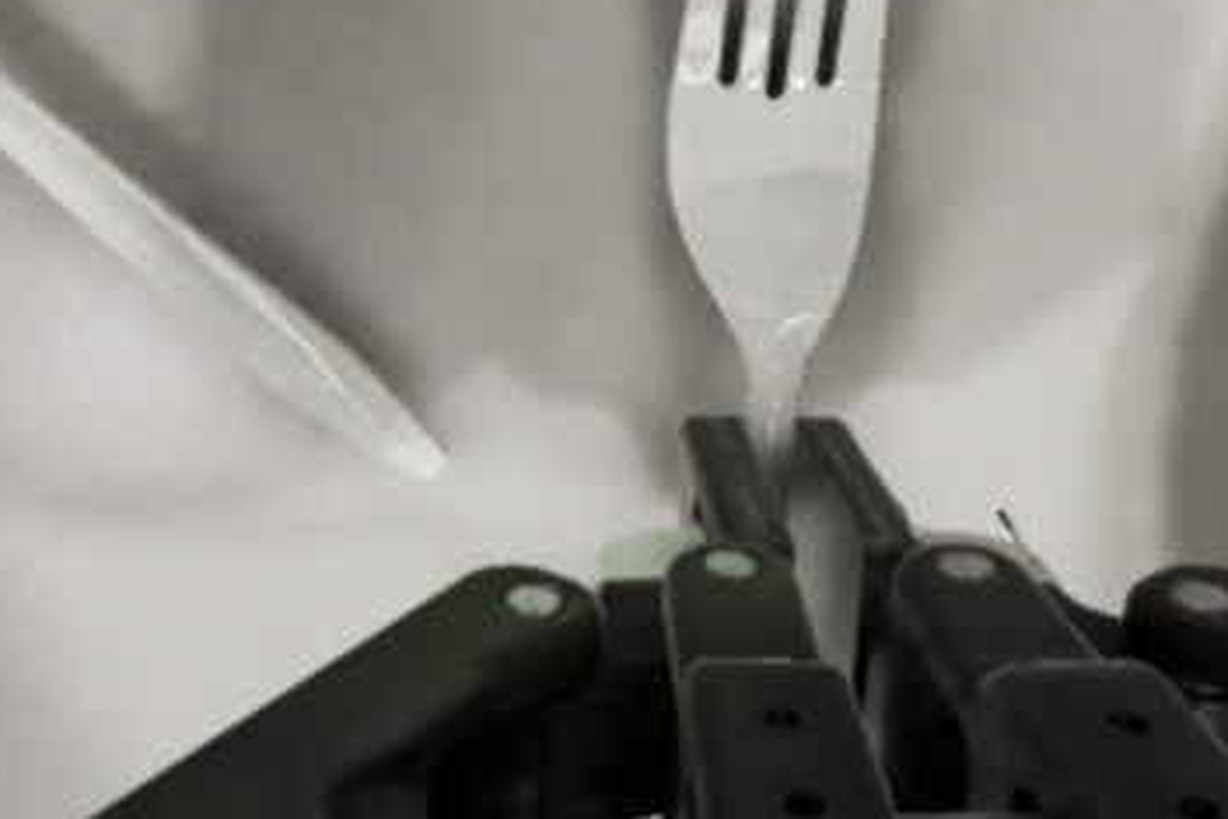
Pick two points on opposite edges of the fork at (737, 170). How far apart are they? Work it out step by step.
True size: about 2.4 cm
Edge pixels: (668, 164), (866, 182)
Size in the image = sqrt((866 - 668)^2 + (182 - 164)^2) = 199 px
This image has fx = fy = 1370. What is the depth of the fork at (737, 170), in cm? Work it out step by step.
Distance from the camera = focal length * true size / size in the image = 1370 * 2.4 / 199 = 16.5 cm
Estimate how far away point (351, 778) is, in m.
0.096
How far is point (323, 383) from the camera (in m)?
0.169
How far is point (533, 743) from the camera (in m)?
0.117
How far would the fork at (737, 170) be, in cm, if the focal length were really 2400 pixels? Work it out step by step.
Distance from the camera = focal length * true size / size in the image = 2400 * 2.4 / 199 = 28.9 cm
